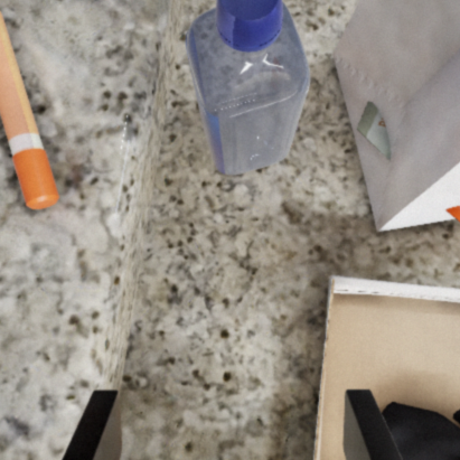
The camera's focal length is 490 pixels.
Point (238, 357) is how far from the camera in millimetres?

356

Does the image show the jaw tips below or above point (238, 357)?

Below.

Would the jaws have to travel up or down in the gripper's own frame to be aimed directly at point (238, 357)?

down

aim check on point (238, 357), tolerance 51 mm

No.

